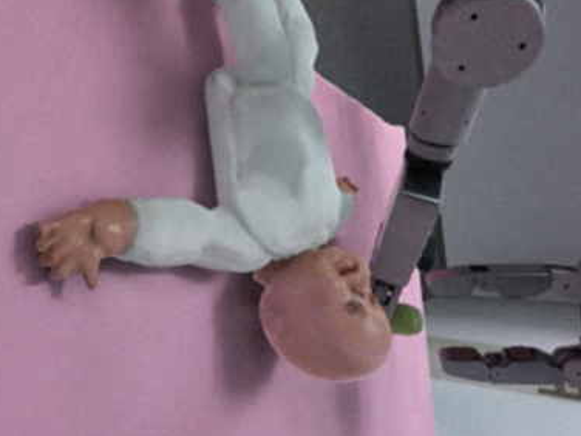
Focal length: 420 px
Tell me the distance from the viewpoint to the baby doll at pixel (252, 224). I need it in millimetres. Approximately 368 millimeters.
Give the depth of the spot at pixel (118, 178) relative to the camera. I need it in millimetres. About 296 millimeters from the camera.
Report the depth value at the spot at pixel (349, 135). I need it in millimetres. It's roughly 771 millimeters from the lens.
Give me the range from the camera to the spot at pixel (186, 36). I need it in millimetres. Roughly 374 millimeters.
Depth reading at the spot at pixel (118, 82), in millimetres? Somewhere near 296 millimeters.
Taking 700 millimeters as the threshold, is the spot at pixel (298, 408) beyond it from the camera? no
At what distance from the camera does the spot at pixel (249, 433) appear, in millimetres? Around 442 millimeters.
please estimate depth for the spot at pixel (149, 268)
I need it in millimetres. That's 324 millimeters.
